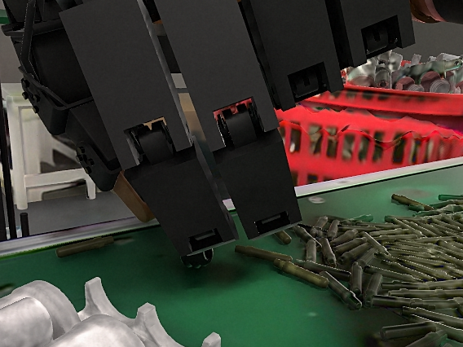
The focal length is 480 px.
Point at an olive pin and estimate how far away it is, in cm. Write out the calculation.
Pixel: (315, 280)
Edges: (273, 262), (328, 284)
Size in pixels = √((328 − 273)² + (284 − 262)²) = 59 px
Physical size ≈ 3.2 cm
Depth = focal length × physical size / size in pixels = 480 × 3.2 / 59 = 26.0 cm
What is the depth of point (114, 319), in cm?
14.4
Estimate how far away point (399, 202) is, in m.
0.379
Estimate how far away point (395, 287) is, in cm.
25.1
